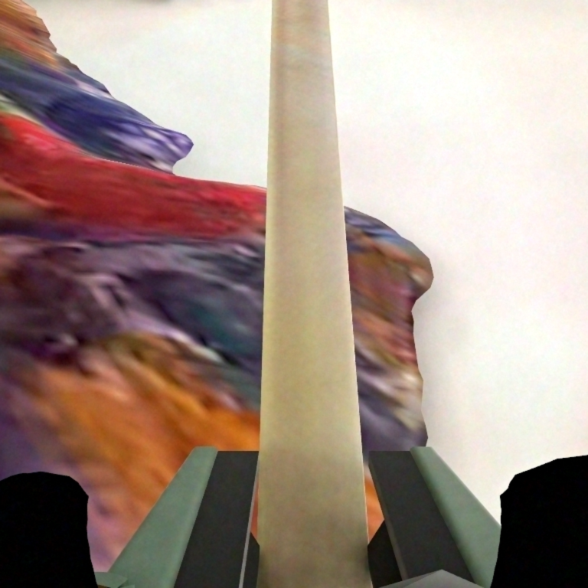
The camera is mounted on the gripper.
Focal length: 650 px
the light wooden ruler seen at (303, 502) camera depth = 12.5 centimeters.
the spot at pixel (113, 328) camera distance = 20.8 centimeters.
straight-line distance the spot at pixel (113, 328) to the light wooden ruler seen at (303, 502) = 10.6 centimeters.
the spot at pixel (341, 373) depth = 14.3 centimeters.
